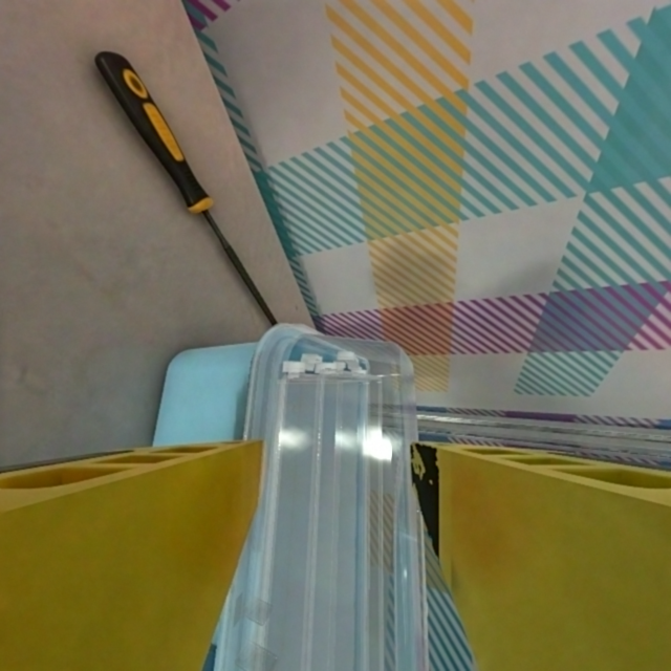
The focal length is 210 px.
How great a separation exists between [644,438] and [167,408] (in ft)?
1.79

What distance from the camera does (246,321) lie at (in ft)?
0.55

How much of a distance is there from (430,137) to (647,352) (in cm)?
33.1

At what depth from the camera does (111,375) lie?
93mm

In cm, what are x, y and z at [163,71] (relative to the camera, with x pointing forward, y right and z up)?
(11.7, -9.5, 14.5)

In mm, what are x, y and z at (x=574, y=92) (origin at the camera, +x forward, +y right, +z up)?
(141, 157, 160)

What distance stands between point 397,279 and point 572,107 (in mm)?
163

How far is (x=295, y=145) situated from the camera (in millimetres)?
193

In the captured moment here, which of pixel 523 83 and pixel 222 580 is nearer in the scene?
pixel 222 580

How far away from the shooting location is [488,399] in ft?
1.13

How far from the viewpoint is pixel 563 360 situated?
0.879ft

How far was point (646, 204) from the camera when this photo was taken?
0.17 metres

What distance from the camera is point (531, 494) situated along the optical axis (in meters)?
0.03

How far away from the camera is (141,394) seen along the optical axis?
102 millimetres

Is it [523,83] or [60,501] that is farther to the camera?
[523,83]

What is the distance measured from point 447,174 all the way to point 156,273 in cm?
22.6

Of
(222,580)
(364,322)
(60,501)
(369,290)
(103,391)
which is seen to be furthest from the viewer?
(364,322)
